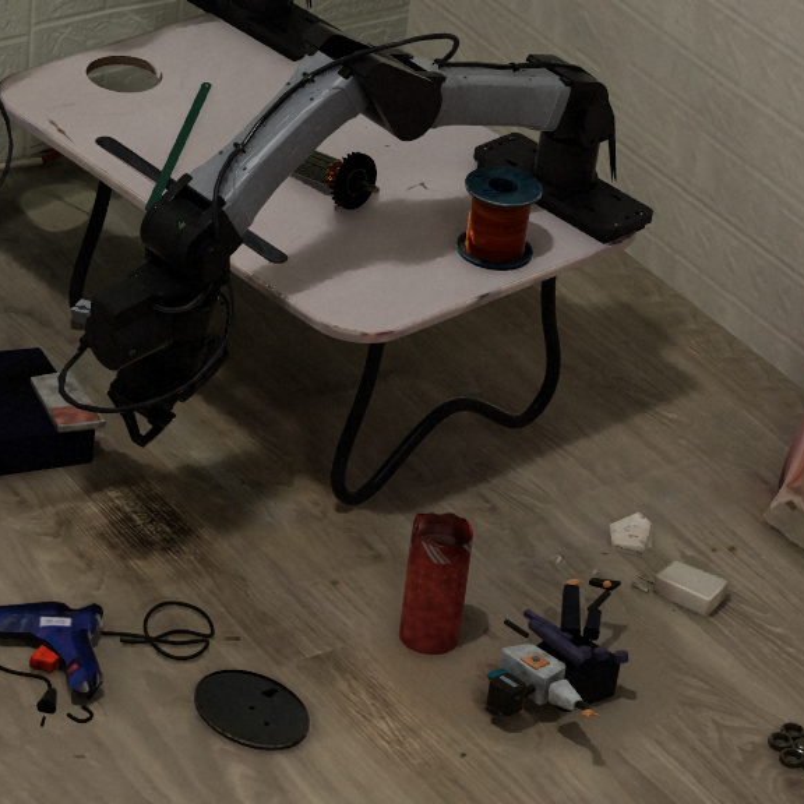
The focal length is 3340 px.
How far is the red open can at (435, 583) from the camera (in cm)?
322.2
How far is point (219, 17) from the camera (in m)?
3.706
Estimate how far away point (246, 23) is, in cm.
367.1
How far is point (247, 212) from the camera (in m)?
3.086
